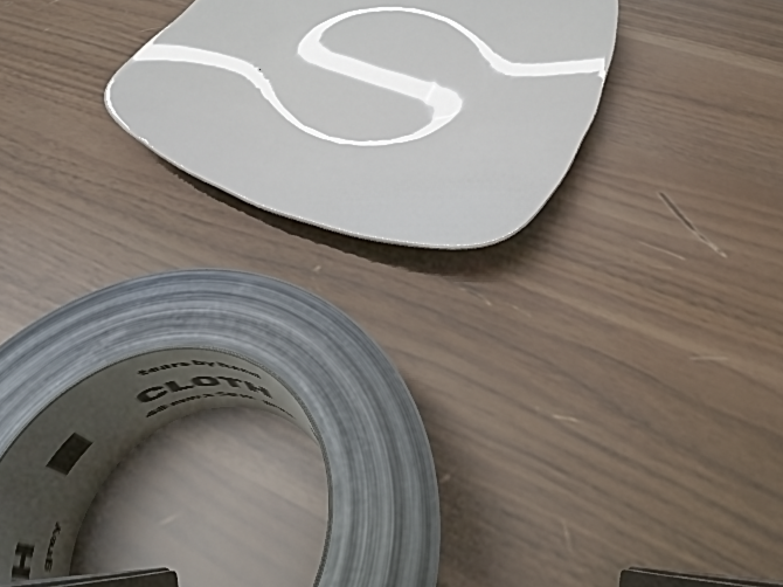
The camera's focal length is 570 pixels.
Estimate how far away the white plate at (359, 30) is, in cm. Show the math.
Physical size ≈ 21.5 cm
Opposite edges: (161, 30), (587, 130)
Size in the image = √((587 − 161)² + (130 − 30)²) = 438 px
Distance = focal length × physical size / size in the image = 570 × 21.5 / 438 = 28.0 cm
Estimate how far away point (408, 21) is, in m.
0.31
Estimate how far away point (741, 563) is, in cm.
17.2
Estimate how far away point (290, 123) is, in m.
0.27
